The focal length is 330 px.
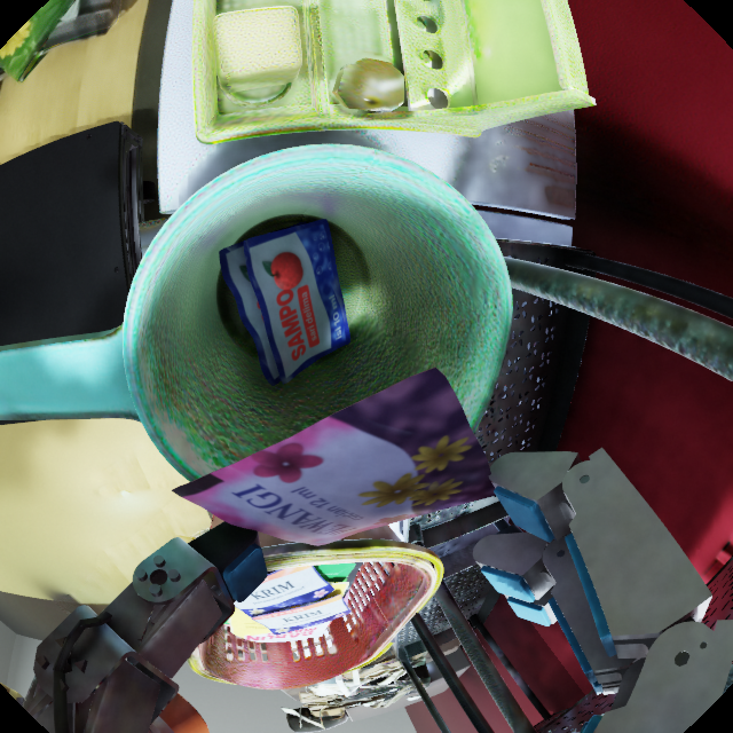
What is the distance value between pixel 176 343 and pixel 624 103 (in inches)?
17.46

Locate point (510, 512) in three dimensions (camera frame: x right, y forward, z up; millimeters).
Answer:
(49, 99, -50)

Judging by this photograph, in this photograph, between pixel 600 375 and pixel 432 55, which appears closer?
pixel 432 55

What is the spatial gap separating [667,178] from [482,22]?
0.22m

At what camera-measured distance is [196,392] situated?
0.490 feet

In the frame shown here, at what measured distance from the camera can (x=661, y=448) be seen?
23.9cm

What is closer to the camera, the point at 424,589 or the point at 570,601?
the point at 570,601

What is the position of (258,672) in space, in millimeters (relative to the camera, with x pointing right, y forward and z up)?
(-116, 238, -329)

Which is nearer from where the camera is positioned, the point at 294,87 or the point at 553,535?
the point at 553,535

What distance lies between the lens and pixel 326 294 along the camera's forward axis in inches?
8.62

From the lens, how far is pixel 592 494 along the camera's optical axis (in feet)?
0.23

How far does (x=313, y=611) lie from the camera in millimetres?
235

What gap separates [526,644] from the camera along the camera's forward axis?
0.43 meters

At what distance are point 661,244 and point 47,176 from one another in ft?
2.78

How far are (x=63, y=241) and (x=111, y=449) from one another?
2.654ft

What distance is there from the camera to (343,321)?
237 millimetres

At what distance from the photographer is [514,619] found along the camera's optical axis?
46.8 cm
